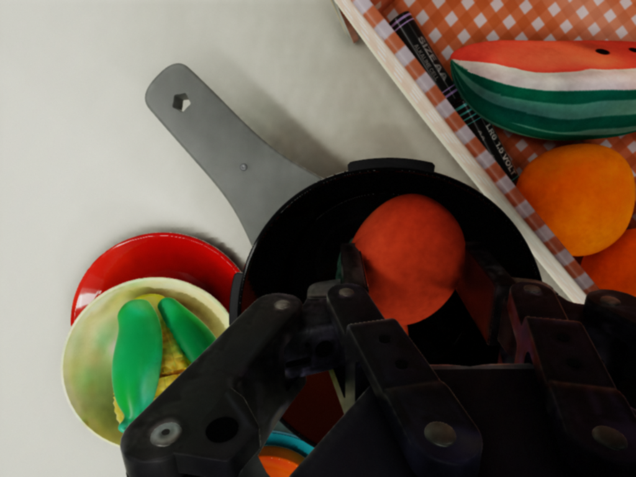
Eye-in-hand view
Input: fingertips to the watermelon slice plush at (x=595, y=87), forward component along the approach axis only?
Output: Around 0.050 metres
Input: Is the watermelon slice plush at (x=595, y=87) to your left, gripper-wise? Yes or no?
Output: No
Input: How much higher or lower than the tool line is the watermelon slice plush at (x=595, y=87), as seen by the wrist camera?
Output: 0.063 metres up
